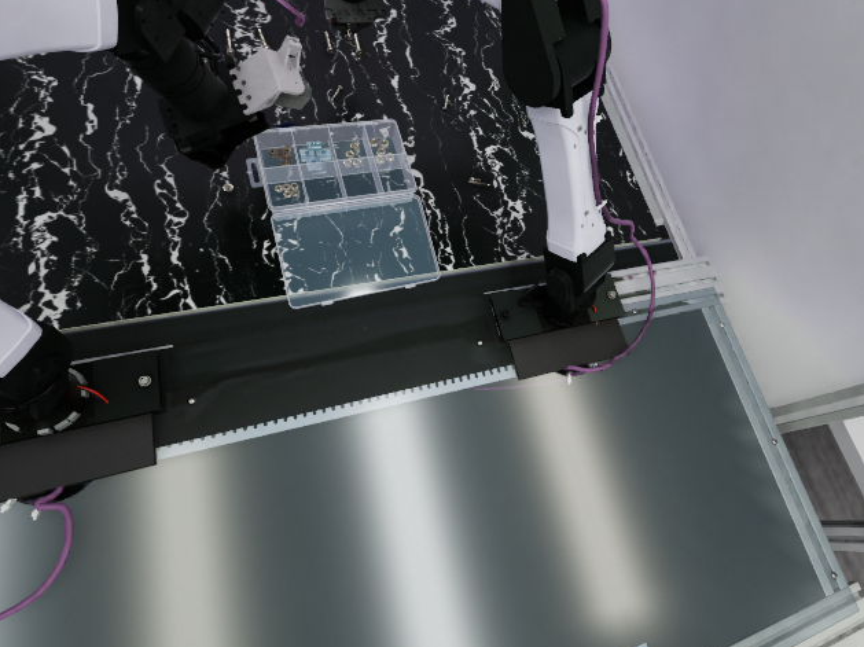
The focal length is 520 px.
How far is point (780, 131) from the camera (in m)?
0.759
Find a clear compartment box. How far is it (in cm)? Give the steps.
Pixel: (370, 210)
Endpoints: (271, 225), (416, 186)
Apparent size = sqrt((416 - 271)^2 + (225 - 186)^2) = 150 px
Real size: about 21.1 cm
Distance from the camera = focal length * real size / apparent size = 520 * 21.1 / 150 = 73.1 cm
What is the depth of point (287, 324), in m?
0.668
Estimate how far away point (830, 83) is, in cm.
68.2
